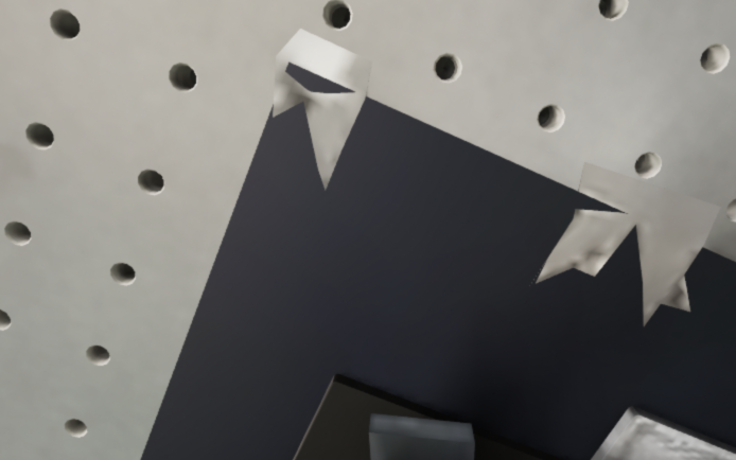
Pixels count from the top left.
- Camera distance of the surface at [735, 222]?
- About 9.8 cm
- Camera distance of the surface at [508, 147]?
- About 9.7 cm
- Camera distance of the surface at [643, 346]?
- About 11.0 cm
- Camera distance of the surface at [198, 7]?
- About 9.2 cm
- Camera distance of the surface at [329, 220]?
- About 10.5 cm
- Camera distance of the surface at [319, 432]?
- About 12.1 cm
